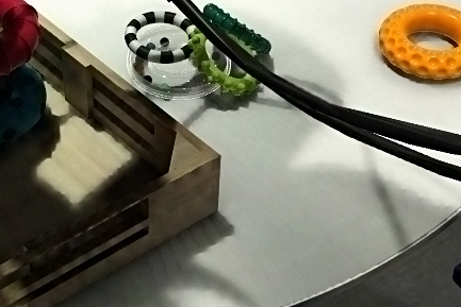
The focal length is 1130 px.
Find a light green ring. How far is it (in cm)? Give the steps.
Location: (210, 67)
Edges: (187, 42), (249, 94)
Apparent size = √((249 − 187)² + (94 − 42)²) = 81 px
Actual size ≈ 6.3 cm
Depth = focal length × actual size ÷ apparent size = 1130 × 6.3 ÷ 81 = 87.9 cm
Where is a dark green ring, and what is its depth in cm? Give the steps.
Location: (214, 13)
Edges: (204, 7), (269, 51)
Apparent size = √((269 − 204)² + (51 − 7)²) = 78 px
Actual size ≈ 6.3 cm
Depth = focal length × actual size ÷ apparent size = 1130 × 6.3 ÷ 78 = 91.3 cm
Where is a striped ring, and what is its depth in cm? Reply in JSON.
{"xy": [164, 56], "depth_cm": 88.3}
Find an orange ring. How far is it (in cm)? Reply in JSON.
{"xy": [397, 41], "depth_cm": 91.5}
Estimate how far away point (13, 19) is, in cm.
80.7
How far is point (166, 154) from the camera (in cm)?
81.2
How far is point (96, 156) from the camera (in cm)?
84.2
